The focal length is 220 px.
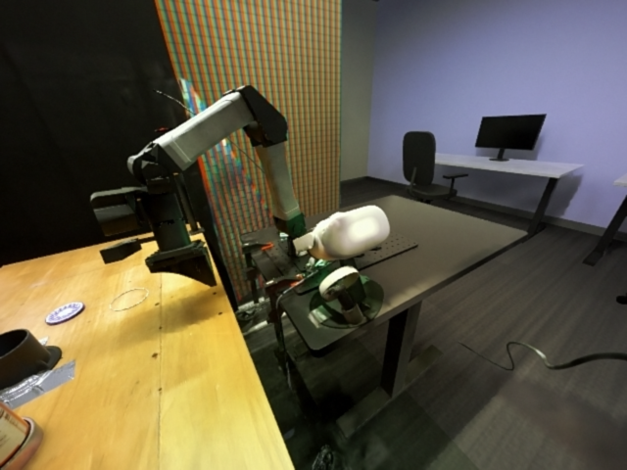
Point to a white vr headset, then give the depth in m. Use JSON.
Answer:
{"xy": [345, 239], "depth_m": 0.417}

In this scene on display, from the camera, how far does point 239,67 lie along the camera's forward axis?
3.665 ft

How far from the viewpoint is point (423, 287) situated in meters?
0.572

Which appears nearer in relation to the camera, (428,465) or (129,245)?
(129,245)

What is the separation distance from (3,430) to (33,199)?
0.802 metres

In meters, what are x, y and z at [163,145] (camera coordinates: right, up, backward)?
(-0.253, 0.151, -0.374)

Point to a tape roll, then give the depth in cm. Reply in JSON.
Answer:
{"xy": [36, 442], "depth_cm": 30.0}

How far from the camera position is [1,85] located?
627 millimetres

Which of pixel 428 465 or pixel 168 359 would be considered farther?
pixel 428 465

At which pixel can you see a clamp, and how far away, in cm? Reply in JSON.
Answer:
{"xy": [272, 291], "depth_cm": 55.3}

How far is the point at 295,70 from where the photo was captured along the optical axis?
1.251m

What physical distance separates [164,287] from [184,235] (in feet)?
0.860

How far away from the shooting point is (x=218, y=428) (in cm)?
31.1

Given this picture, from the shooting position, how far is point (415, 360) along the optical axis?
1165 millimetres

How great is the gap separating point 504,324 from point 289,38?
2.148 m

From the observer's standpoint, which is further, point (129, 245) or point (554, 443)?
point (554, 443)

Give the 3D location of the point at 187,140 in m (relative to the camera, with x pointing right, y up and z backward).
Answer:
(-0.227, 0.170, -0.401)

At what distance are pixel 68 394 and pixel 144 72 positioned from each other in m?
0.936

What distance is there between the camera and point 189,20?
967 millimetres

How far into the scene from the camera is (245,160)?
4.243ft
